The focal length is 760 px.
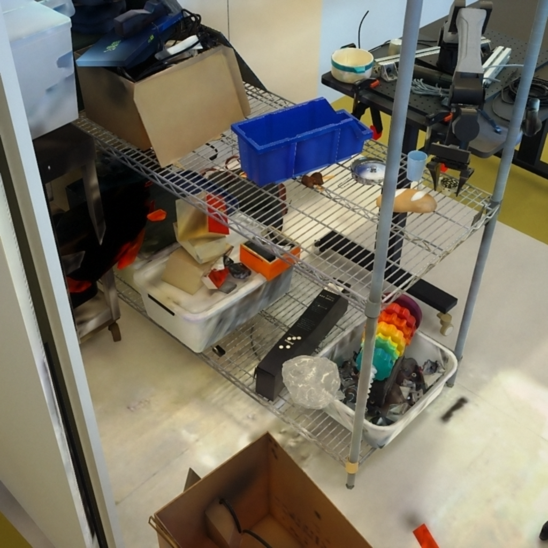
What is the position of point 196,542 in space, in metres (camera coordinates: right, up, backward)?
(-0.171, -0.593, -1.690)

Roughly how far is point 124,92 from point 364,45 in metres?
2.002

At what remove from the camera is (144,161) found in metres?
2.682

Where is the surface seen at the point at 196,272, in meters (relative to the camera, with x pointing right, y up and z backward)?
(-0.223, 0.004, -2.207)

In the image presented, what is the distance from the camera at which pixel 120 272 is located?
2537mm

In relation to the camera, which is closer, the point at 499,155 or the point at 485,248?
the point at 485,248

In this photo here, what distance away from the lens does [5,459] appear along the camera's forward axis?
1897 mm

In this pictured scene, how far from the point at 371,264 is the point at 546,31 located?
0.982 metres

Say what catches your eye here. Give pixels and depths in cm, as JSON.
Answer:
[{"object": "blue plastic bin", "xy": [268, 152], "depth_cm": 187.2}, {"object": "cardboard box", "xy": [198, 119], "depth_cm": 207.9}, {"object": "cream bowl", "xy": [342, 69], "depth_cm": 226.3}]

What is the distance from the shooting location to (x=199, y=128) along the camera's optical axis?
2084 mm

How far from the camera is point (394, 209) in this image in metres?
1.853

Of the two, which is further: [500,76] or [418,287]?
[418,287]

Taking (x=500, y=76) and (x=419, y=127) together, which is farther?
(x=500, y=76)

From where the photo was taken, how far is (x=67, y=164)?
2.001 m

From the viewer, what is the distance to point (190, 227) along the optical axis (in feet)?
7.084

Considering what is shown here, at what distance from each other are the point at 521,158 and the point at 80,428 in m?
2.472

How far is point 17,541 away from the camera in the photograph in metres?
1.981

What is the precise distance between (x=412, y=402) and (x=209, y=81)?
41.56 inches
